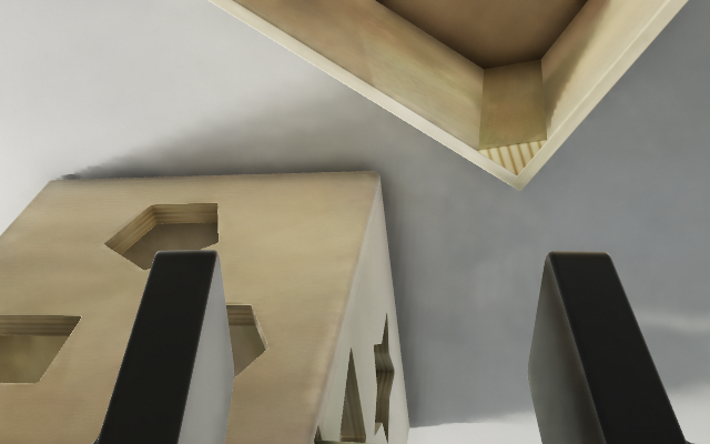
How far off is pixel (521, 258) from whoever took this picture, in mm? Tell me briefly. The depth at pixel (521, 258) is 324 millimetres.
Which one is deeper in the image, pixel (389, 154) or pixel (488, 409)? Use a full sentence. Between pixel (488, 409) and pixel (389, 154), the more distant from the lens is pixel (488, 409).
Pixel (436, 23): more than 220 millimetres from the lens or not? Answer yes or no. yes
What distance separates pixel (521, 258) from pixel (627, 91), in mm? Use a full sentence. The segment joining pixel (521, 258) and pixel (627, 91) has a length of 79 millimetres.
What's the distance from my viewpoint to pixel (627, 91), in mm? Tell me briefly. Looking through the camera, pixel (627, 91) is about 279 millimetres away.
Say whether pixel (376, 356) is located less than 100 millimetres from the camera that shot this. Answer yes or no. no
